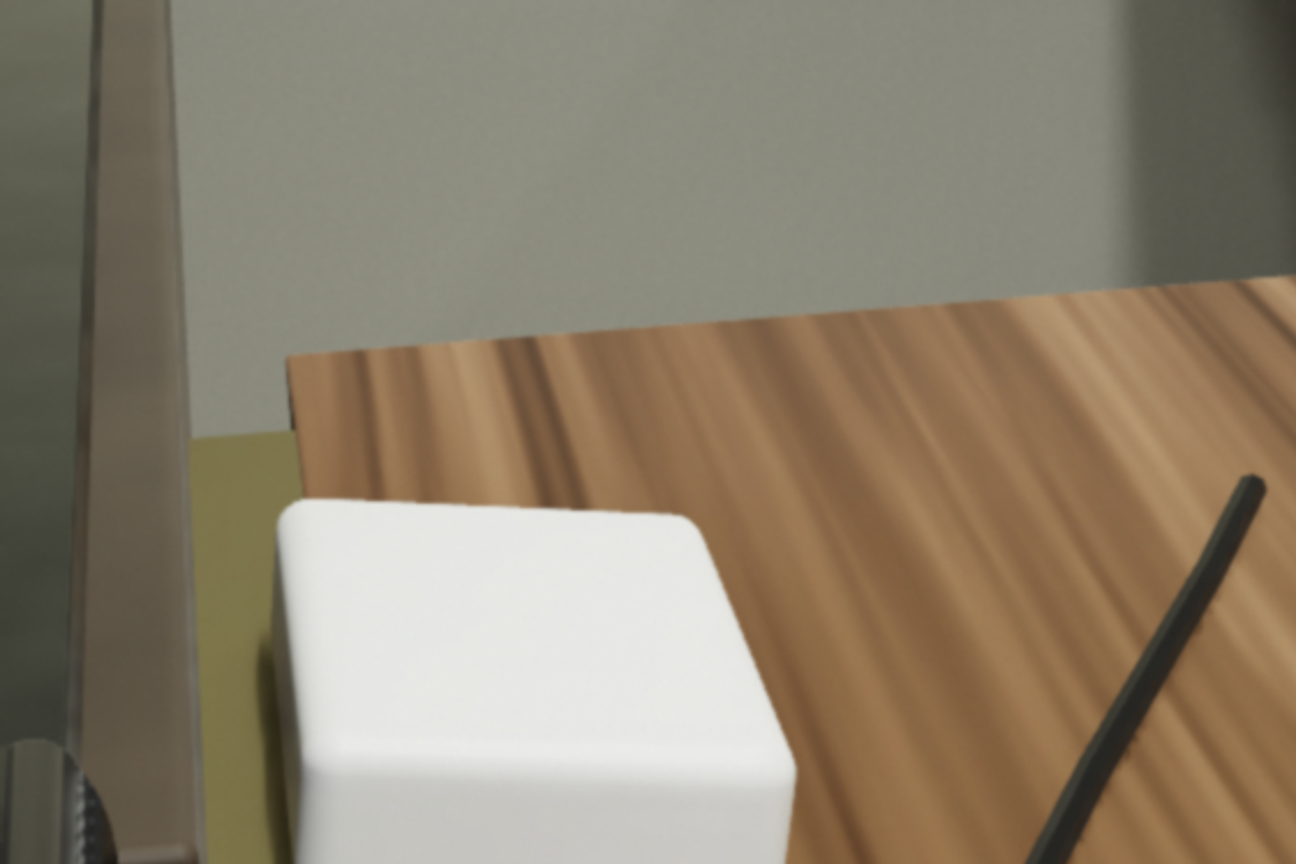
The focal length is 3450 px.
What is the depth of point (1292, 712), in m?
0.398
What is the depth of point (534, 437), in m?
0.488
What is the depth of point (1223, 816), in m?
0.374
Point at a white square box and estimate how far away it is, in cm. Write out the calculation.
Pixel: (393, 627)
Endpoints: (277, 703), (775, 714)
Apparent size = √((775 − 277)² + (714 − 703)²) = 498 px
Physical size ≈ 5.1 cm
Distance = focal length × physical size ÷ apparent size = 3450 × 5.1 ÷ 498 = 35.3 cm
